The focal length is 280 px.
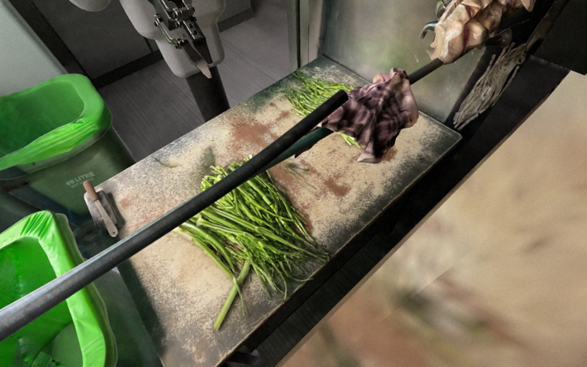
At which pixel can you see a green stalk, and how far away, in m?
[247,223], 0.695 m

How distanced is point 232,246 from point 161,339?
24.3 cm

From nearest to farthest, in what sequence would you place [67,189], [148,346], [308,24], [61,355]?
[148,346], [61,355], [308,24], [67,189]

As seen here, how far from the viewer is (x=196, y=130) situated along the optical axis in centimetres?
96.5

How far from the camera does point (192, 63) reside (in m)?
0.416

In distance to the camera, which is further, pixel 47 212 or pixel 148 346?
pixel 148 346

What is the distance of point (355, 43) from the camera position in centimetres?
100.4

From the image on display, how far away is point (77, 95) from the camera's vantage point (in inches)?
50.64

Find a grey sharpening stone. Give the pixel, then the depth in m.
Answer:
(102, 199), 0.801 m

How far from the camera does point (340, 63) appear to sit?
1.116 meters

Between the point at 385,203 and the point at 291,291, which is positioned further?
the point at 385,203

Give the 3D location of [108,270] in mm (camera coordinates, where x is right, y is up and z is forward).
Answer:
(-146, -69, 219)

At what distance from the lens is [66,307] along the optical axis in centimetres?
84.5

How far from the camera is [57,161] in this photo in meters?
1.095

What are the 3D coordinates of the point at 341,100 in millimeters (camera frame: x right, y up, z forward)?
(41, 72, 240)

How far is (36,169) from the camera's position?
106.3cm

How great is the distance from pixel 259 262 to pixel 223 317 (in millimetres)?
138

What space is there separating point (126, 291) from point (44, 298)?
74.3 centimetres

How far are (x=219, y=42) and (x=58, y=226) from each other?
2.396 feet
